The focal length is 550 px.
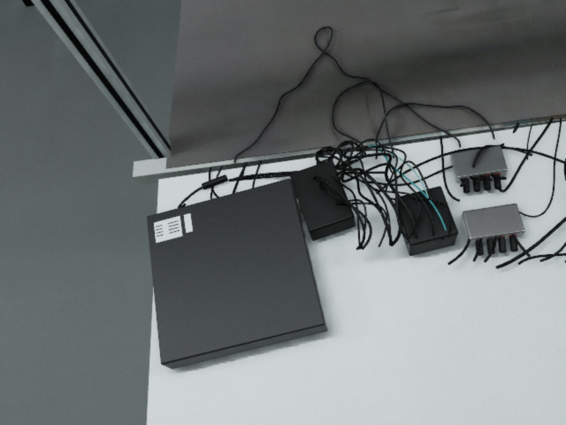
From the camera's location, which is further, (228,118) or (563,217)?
(228,118)

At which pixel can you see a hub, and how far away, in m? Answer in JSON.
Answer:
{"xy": [488, 161], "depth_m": 1.058}

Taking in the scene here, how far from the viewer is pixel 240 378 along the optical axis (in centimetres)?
99.5

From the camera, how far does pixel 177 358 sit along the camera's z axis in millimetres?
974

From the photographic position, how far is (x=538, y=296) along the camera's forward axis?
962mm

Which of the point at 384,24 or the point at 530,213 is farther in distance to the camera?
the point at 384,24

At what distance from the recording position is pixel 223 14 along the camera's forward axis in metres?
1.37

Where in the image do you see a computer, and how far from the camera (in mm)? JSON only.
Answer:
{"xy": [225, 297], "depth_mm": 1005}

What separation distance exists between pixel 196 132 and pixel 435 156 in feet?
1.71

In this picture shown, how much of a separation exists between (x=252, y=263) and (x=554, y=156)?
2.025ft

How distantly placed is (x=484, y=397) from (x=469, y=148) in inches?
18.70

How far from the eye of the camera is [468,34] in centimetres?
121.2

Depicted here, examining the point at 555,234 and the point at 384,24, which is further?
the point at 384,24

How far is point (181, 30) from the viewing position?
137.2 centimetres

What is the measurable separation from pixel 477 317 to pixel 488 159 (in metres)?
0.30

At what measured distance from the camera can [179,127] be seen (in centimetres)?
124.7

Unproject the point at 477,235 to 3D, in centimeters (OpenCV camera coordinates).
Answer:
(35.3, 4.1, 100.2)

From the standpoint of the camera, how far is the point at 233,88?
1266 mm

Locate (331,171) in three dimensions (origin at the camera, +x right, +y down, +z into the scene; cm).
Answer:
(9.5, -8.1, 108.1)
